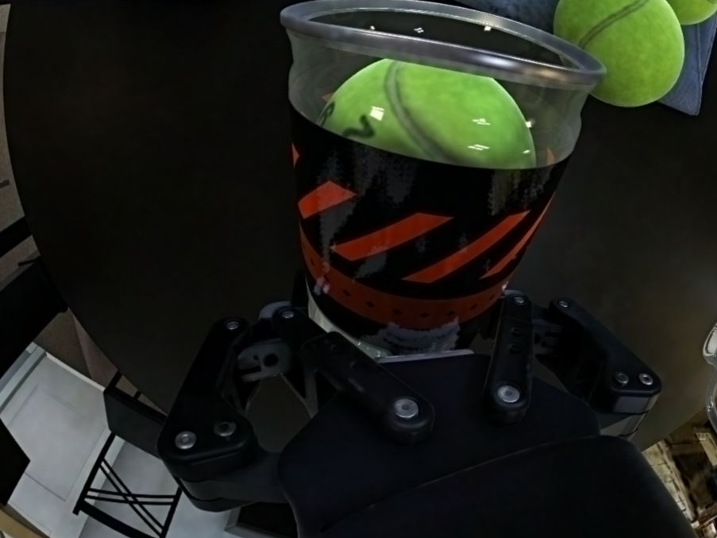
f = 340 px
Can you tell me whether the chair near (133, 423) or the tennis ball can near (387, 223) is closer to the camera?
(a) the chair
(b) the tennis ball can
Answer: b
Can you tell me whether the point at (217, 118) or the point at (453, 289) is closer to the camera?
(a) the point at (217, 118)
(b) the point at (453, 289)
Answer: b
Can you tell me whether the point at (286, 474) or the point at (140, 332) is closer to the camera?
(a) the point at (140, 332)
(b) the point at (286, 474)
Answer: b
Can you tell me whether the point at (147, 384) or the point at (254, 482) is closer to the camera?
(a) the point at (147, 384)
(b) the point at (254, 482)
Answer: b
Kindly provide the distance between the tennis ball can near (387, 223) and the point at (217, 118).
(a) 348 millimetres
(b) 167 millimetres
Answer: b
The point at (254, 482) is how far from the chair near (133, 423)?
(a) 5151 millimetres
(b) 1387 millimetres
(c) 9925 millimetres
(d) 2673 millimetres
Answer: b
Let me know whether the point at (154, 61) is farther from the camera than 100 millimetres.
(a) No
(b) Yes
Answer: b
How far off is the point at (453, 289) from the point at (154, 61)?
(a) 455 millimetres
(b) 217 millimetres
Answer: b
